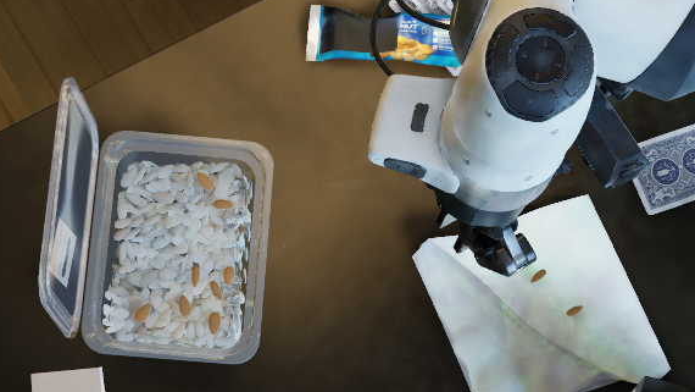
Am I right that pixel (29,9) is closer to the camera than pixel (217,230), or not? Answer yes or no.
No
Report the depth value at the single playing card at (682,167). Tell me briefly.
That's 1.76 m.
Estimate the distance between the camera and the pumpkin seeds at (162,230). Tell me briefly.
It's 1.66 m away.
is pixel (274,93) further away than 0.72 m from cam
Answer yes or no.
Yes
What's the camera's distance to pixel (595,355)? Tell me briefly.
1.69 m, roughly.
